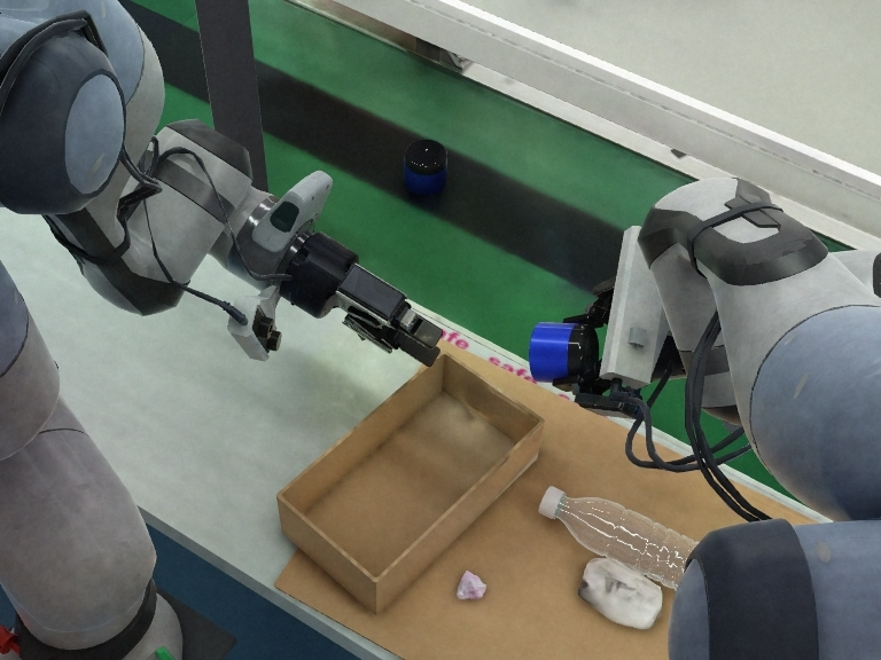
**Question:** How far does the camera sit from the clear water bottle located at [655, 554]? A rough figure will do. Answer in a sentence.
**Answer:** The depth of the clear water bottle located at [655, 554] is 1.2 m.

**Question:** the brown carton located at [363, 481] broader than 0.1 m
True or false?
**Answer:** true

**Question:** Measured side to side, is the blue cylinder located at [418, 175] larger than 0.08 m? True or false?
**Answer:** false

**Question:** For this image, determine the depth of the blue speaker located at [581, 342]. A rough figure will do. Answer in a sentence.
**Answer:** The camera sees the blue speaker located at [581, 342] at a depth of 1.1 m.

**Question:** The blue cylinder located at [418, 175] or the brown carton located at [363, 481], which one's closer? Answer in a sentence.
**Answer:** For the brown carton located at [363, 481] versus the blue cylinder located at [418, 175], closer to the camera is the brown carton.

